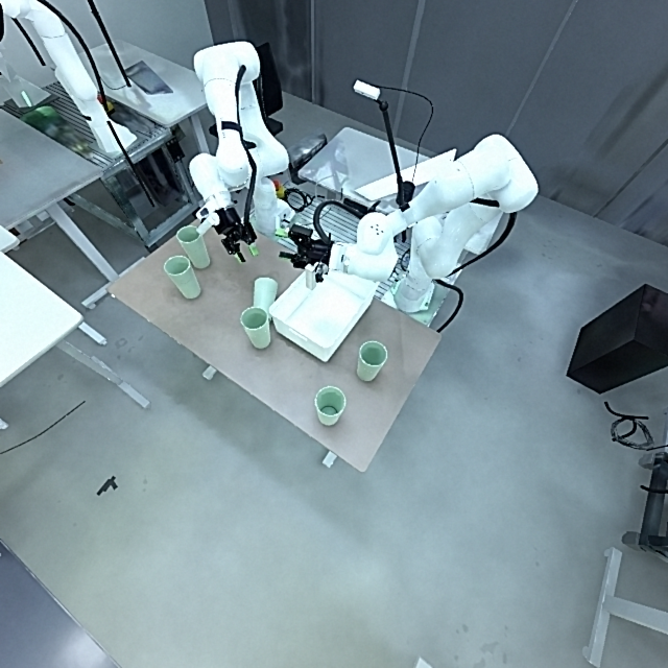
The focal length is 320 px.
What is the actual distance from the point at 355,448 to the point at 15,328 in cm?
130.4

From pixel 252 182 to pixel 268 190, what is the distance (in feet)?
1.392

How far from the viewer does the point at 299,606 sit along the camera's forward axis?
5.001 ft

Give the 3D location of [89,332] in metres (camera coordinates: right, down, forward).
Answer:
(-1.592, -0.010, 2.075)

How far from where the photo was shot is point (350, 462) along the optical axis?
99.7 cm

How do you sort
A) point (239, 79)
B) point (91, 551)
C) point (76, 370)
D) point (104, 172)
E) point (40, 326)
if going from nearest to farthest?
1. point (239, 79)
2. point (40, 326)
3. point (91, 551)
4. point (104, 172)
5. point (76, 370)

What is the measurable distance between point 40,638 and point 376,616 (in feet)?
4.991

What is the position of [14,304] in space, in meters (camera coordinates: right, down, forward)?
(-1.220, -0.113, 1.217)

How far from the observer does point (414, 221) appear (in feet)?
3.098

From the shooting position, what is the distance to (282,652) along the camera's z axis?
1.444 metres

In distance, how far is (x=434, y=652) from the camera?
146.9 cm

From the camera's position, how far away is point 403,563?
5.336 feet

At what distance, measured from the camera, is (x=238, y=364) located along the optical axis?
113.6 cm

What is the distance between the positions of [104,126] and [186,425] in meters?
1.764

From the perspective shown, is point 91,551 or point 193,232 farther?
point 91,551

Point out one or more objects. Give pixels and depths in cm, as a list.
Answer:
- green cup (335, 405): 105.1 cm

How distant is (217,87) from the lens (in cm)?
99.1

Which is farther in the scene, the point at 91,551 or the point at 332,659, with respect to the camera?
the point at 91,551
